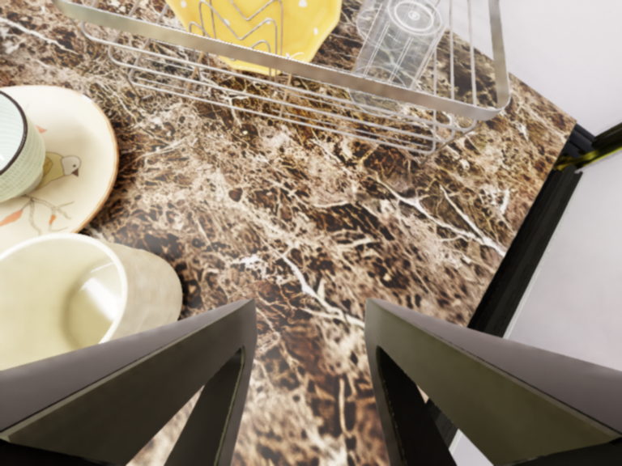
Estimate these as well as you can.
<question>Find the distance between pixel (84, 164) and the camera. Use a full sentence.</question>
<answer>The estimated depth of pixel (84, 164) from the camera is 0.255 m.</answer>
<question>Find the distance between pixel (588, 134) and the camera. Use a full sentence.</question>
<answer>The estimated depth of pixel (588, 134) from the camera is 0.420 m.</answer>
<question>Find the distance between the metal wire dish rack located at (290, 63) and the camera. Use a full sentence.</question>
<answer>The estimated depth of the metal wire dish rack located at (290, 63) from the camera is 0.202 m.</answer>
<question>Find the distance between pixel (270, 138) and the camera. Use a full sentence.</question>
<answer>The estimated depth of pixel (270, 138) from the camera is 0.306 m.</answer>
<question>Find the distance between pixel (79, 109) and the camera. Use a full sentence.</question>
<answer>The estimated depth of pixel (79, 109) from the camera is 0.263 m.</answer>
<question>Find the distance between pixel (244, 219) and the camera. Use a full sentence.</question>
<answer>The estimated depth of pixel (244, 219) from the camera is 0.271 m.</answer>
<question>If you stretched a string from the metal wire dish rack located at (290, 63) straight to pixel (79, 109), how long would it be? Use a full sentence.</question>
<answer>Measured point to point, the metal wire dish rack located at (290, 63) and pixel (79, 109) are 0.239 m apart.</answer>
